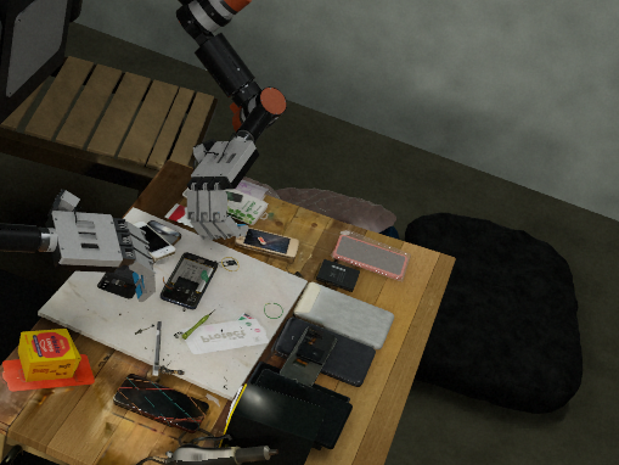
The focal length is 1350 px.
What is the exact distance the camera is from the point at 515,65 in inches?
178.31

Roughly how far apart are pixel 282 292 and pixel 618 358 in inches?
66.74

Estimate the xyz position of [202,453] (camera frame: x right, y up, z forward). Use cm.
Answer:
(-18.1, -37.4, 229.1)

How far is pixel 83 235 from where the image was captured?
235.5cm

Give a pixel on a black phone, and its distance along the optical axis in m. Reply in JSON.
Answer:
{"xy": [138, 391], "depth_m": 2.457}

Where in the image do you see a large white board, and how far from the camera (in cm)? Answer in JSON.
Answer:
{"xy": [221, 369], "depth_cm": 255.1}

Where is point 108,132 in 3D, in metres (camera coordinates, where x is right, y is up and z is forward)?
(-0.508, 0.254, 3.423)

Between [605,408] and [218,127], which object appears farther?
[218,127]

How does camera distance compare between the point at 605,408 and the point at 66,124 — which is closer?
the point at 66,124

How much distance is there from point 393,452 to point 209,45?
1252 millimetres

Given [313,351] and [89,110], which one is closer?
[313,351]

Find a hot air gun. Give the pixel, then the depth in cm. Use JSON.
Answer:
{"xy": [197, 460], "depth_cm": 228.7}

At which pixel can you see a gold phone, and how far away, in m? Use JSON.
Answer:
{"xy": [279, 242], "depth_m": 2.893}

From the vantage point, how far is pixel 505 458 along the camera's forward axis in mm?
3650

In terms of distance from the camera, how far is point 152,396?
8.055 ft

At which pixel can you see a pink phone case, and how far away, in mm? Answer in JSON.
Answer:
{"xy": [364, 257], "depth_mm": 2930}

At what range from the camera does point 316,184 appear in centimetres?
447.4

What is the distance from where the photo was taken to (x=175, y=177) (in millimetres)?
3021

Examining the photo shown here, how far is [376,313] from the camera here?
2.792 metres

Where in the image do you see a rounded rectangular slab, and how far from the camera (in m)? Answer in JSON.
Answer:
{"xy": [342, 358], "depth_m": 2.656}

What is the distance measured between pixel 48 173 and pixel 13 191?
149 millimetres

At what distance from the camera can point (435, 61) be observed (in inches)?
181.31

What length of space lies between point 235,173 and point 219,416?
548 millimetres
